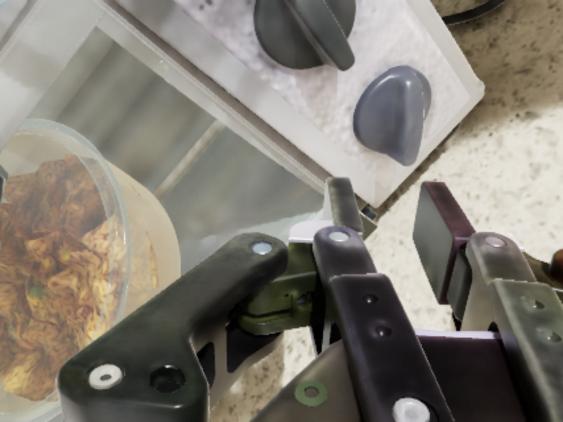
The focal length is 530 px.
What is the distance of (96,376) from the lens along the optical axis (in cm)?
8.3

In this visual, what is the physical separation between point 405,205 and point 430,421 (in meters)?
0.24

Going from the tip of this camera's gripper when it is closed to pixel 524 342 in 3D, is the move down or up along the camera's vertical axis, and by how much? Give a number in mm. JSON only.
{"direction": "down", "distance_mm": 23}

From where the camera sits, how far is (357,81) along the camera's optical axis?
21.3 centimetres

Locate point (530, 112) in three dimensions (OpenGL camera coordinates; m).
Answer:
(0.131, 0.051, -0.277)

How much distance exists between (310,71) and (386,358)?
0.462 feet

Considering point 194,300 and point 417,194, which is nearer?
point 194,300

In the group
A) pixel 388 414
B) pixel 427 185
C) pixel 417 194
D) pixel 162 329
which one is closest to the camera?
pixel 388 414

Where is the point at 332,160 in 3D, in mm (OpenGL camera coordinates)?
(23, 22, -234)

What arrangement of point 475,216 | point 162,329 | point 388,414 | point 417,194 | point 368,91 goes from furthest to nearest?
point 417,194 → point 475,216 → point 368,91 → point 162,329 → point 388,414

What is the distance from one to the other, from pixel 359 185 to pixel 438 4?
0.16 m

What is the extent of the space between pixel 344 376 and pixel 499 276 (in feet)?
0.15

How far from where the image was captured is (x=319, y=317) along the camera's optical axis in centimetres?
12.8

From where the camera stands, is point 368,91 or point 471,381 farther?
point 368,91

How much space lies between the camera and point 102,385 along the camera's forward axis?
0.08m

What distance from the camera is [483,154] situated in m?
0.28

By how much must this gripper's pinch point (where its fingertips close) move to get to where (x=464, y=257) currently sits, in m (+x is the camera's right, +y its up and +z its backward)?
(0.013, -0.013, 0.041)

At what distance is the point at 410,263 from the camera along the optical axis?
0.946 ft

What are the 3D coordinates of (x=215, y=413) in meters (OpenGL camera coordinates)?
(-0.041, -0.127, -0.331)

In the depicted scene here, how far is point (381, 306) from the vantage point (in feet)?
0.31

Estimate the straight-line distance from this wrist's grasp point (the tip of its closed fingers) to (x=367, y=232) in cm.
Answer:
9.2

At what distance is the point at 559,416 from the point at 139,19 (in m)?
0.16

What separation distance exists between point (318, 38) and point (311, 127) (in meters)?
0.05

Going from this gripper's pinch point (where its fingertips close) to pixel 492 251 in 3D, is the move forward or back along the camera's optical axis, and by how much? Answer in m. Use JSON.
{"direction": "back", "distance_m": 0.050}

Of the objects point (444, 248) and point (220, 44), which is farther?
point (220, 44)

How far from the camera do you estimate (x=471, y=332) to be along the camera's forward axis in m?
0.10

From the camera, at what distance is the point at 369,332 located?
0.293 ft
